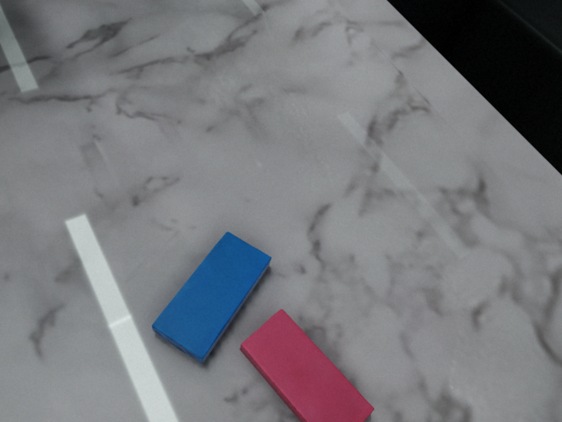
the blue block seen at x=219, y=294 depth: 14.3 cm
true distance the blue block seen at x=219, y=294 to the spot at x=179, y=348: 2.1 cm
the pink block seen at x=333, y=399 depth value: 13.1 cm
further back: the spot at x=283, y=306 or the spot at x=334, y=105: the spot at x=334, y=105
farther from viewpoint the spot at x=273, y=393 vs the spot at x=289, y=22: the spot at x=289, y=22
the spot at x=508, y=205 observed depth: 19.7 cm
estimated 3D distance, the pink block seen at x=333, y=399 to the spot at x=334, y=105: 14.1 cm
